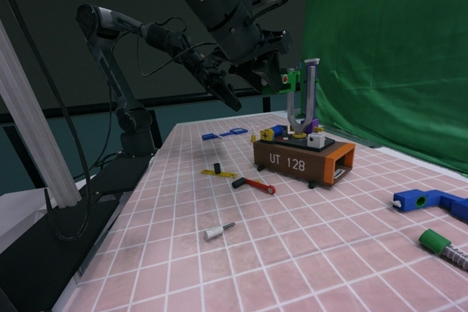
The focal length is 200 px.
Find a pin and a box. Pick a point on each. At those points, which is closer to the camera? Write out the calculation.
Pin: pixel (210, 231), depth ≈ 29.7 cm
Box: pixel (309, 171), depth ≈ 41.6 cm
Compare the depths: 29.7 < 41.6
Closer: pin
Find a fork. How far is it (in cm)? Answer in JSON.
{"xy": [299, 135], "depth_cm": 45.6}
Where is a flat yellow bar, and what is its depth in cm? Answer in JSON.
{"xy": [216, 172], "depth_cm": 50.4}
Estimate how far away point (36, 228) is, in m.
0.36
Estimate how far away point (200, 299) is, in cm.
22.1
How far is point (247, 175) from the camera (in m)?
0.49
